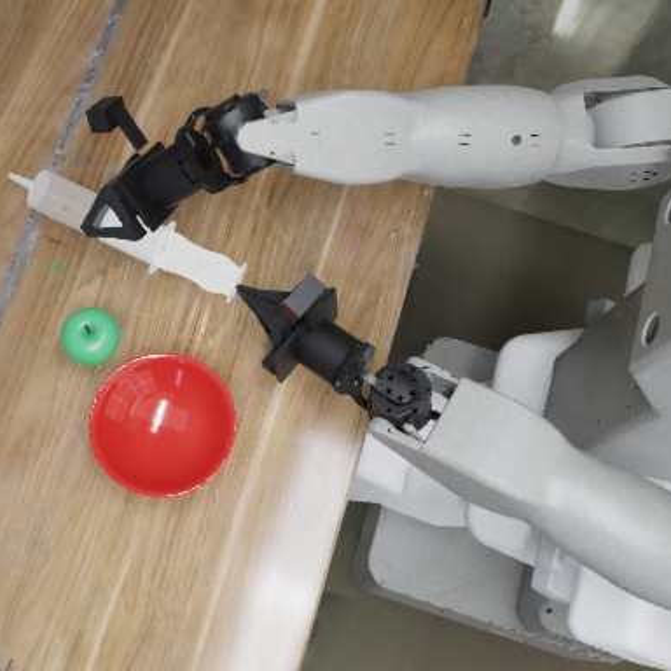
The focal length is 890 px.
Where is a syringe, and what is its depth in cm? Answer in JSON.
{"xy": [177, 254], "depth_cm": 98.0}
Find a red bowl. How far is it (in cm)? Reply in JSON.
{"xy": [142, 446], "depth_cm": 102.8}
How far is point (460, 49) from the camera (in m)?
1.221
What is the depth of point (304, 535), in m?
1.015
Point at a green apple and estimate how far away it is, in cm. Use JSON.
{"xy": [91, 338], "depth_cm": 101.0}
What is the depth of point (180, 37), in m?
1.212
